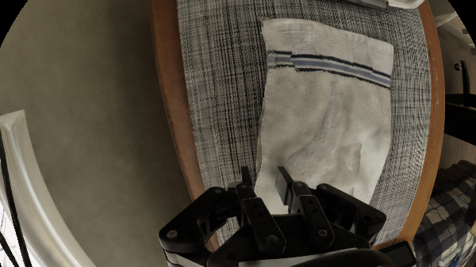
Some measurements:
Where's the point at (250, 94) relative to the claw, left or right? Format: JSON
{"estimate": "left"}
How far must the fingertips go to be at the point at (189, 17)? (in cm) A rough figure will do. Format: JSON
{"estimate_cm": 17}
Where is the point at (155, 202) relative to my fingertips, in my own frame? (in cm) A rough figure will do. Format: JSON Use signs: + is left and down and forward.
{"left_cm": 15, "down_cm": 8, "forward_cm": 6}
